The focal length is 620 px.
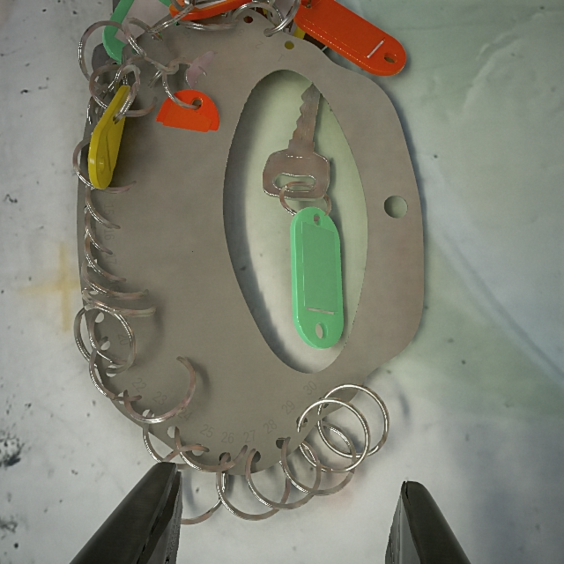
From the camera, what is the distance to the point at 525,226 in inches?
8.84

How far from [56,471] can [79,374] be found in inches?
1.29

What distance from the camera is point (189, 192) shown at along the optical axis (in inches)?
8.59

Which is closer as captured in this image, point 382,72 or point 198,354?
point 198,354

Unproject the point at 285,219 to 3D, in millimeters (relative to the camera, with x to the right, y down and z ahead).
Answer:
(1, -23, 228)

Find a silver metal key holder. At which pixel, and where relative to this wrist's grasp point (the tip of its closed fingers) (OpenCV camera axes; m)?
[190, 356], offset (-0.031, -0.012, 0.105)

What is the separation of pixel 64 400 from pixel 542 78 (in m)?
0.21

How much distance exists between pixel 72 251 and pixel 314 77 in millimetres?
110

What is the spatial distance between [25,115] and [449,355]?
0.18 m

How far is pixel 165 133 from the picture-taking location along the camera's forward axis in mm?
223

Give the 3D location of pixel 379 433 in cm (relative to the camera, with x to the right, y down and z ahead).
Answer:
(3.2, 5.0, 20.6)

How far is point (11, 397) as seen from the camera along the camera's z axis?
213 millimetres

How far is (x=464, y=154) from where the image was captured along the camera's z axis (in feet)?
0.77

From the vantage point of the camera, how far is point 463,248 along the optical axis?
223 mm

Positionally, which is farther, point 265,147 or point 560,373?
point 265,147

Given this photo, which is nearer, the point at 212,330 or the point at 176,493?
the point at 176,493

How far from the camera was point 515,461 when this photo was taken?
0.20m

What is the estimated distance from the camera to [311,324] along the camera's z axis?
20.3cm
